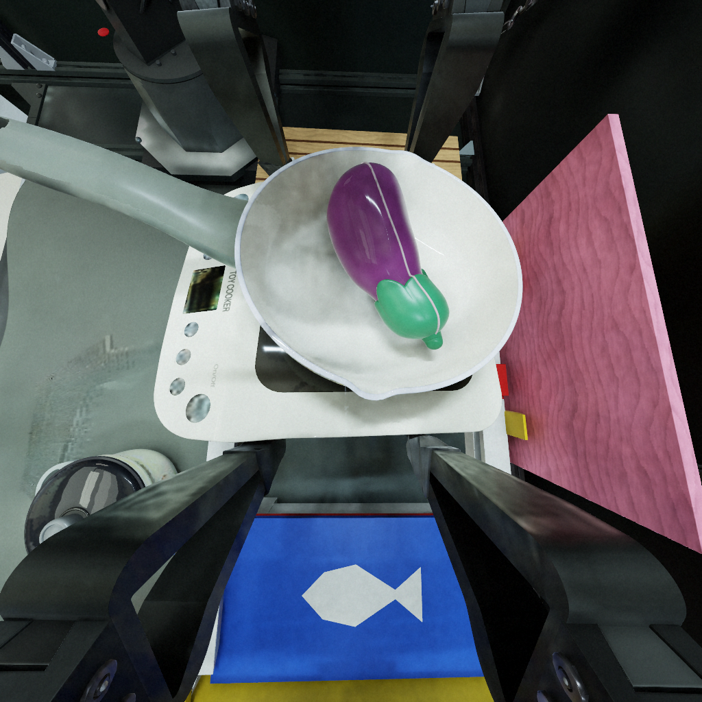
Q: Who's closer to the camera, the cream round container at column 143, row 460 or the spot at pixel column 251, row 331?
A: the spot at pixel column 251, row 331
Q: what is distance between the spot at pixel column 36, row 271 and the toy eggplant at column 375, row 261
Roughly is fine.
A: ~0.54 m
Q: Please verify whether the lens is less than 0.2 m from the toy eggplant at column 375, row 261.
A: yes
